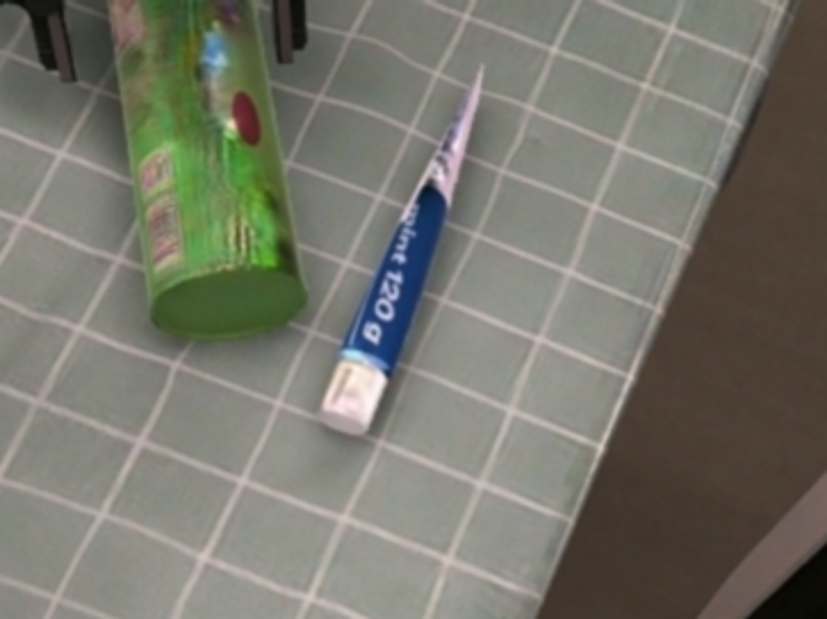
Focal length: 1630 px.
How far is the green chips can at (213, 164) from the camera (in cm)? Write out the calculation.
Physical size ≈ 6.5 cm
Endpoints: (132, 175), (282, 155)
Size in the image = √((282 - 132)² + (175 - 155)²) = 151 px
Depth = focal length × physical size / size in the image = 1630 × 6.5 / 151 = 70.2 cm
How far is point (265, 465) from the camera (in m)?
0.716
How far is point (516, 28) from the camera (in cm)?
82.8
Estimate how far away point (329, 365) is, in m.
0.739
